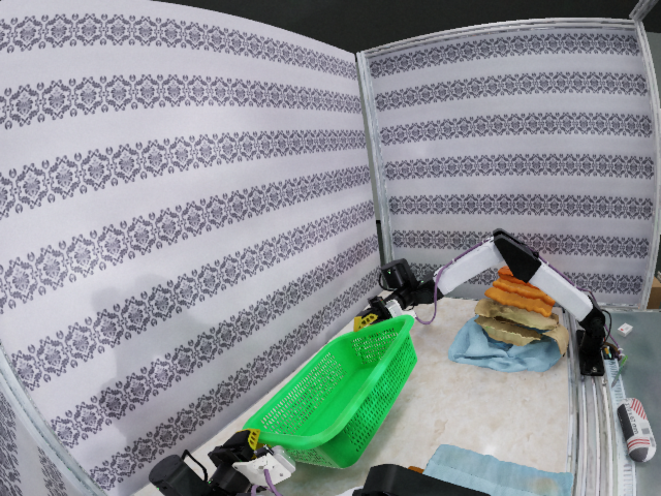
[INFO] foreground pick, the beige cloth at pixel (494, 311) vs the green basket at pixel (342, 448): green basket
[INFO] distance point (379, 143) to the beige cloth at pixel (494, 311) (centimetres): 72.4
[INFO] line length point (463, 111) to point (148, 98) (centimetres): 92.3
